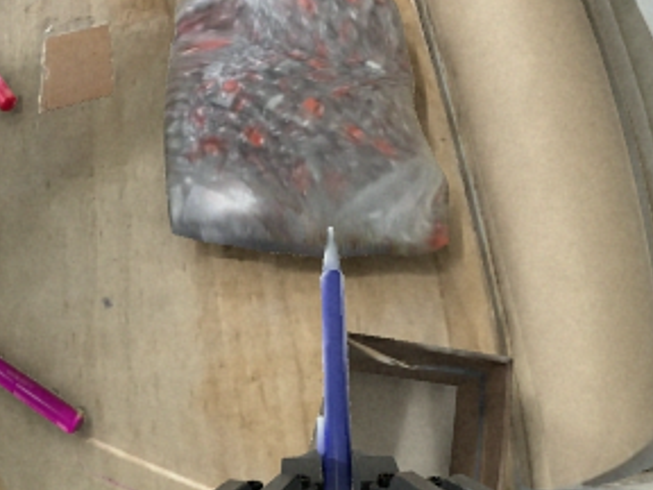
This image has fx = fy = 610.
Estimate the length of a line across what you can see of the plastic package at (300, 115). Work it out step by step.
Real size ~ 16.8 cm
Endpoints: (163, 115), (417, 115)
Size in pixels = 417 - 163 = 254 px
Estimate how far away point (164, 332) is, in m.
0.39
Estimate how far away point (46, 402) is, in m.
0.36
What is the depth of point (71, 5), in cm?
44.9
